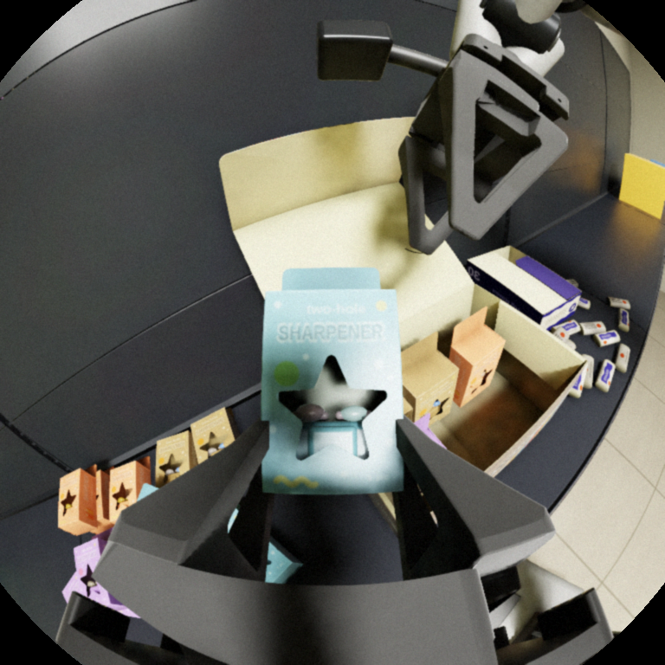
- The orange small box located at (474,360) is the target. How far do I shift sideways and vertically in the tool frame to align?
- It's 13.2 cm right and 4.9 cm down in the gripper's frame.
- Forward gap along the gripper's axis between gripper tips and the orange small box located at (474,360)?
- Around 11.8 cm forward.
